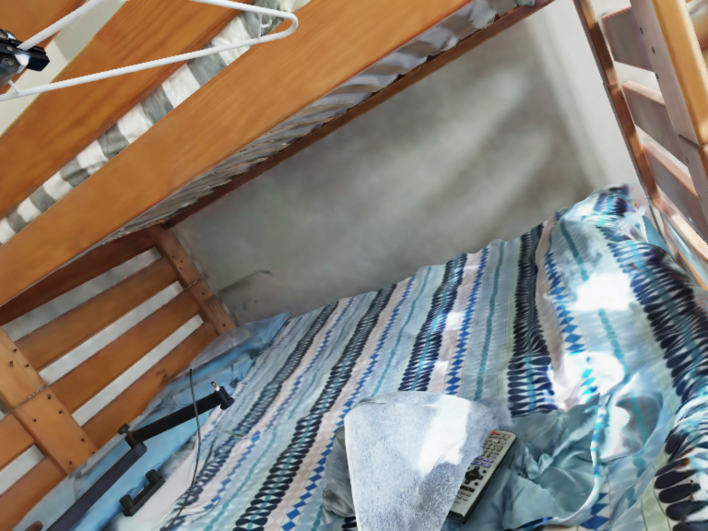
<question>From the camera, how far is the spot at (509,438)?</question>
<answer>798 millimeters</answer>
<question>what depth is the teal cloth at (556,485) at</question>
<answer>653 millimeters</answer>
<question>Checking: how far is the remote control at (468,499) from my camera right now?</question>
<answer>708 millimeters</answer>
<question>How far does the camera sit from the grey cloth at (404,440)?</question>
<answer>772 millimeters</answer>
<question>the depth at the spot at (448,21)?</question>
<answer>1175 millimeters</answer>
